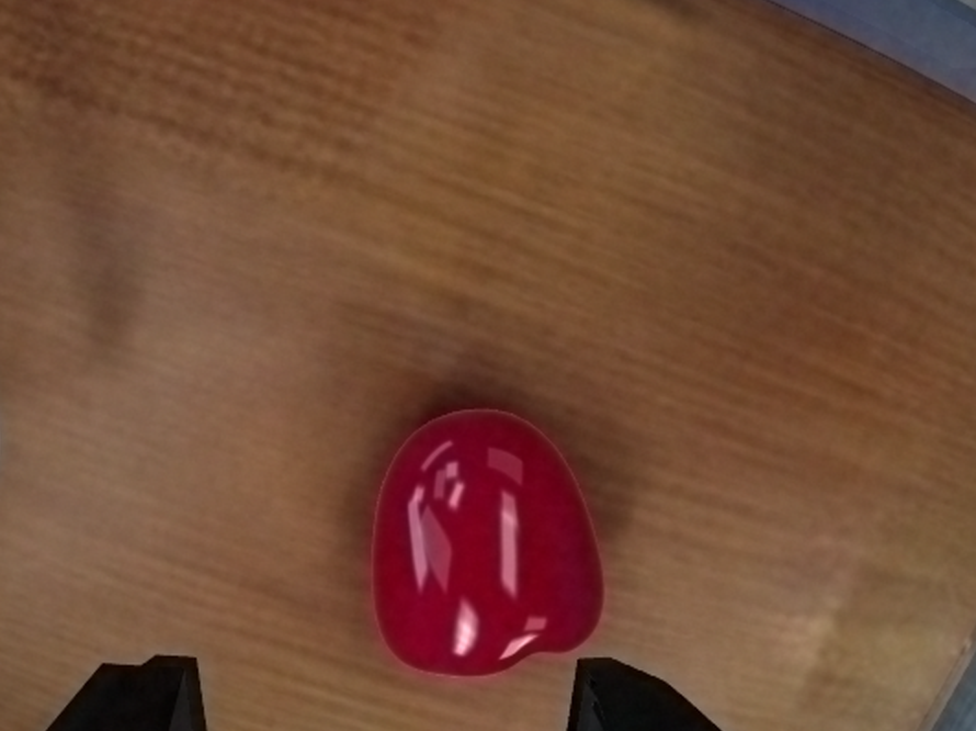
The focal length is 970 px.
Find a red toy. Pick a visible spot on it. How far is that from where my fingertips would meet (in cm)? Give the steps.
Where the fingertips would meet: pixel (383, 726), depth ≈ 11.6 cm
Red toy: pixel (484, 553), depth ≈ 15.7 cm
Ahead = object depth - fingertip depth = 15.7 - 11.6 = 4.1 cm
Right of the fingertips ≈ 1.6 cm
Down from the fingertips ≈ -1.3 cm
Distance = sqrt(ahead^2 + right^2 + down^2) = sqrt(4.1^2 + 1.6^2 + (-1.3)^2) = 4.6 cm
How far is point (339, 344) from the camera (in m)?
0.19
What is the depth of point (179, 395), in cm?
19.0
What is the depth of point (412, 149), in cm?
18.0
